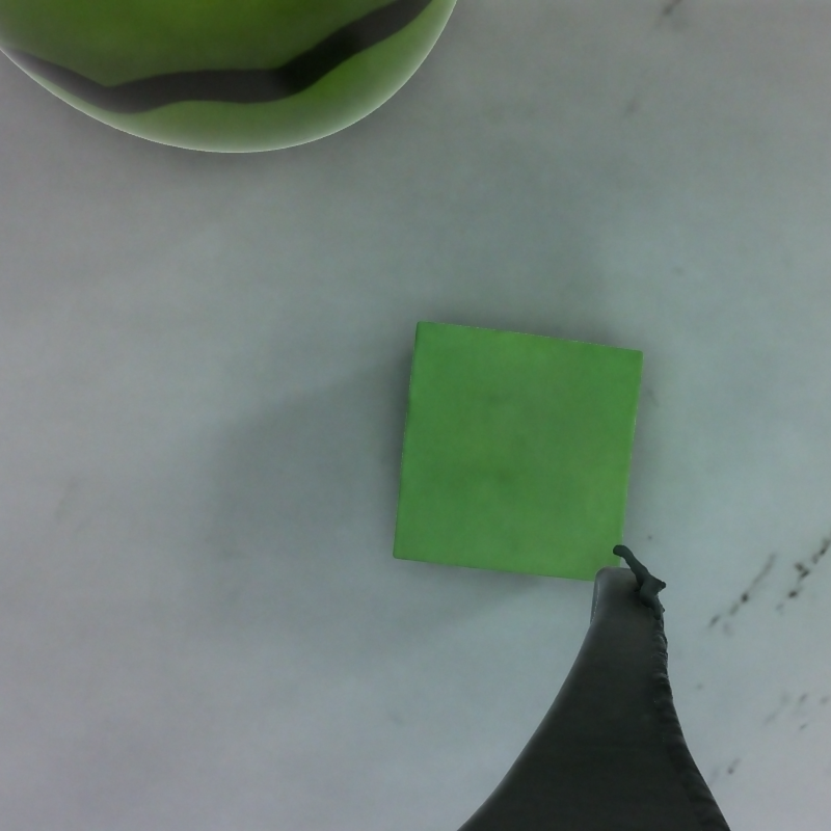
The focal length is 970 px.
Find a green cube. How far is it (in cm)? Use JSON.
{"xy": [542, 463], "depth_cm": 14.3}
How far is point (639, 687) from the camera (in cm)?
8.3
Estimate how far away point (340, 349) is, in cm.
17.5
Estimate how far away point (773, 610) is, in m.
0.177
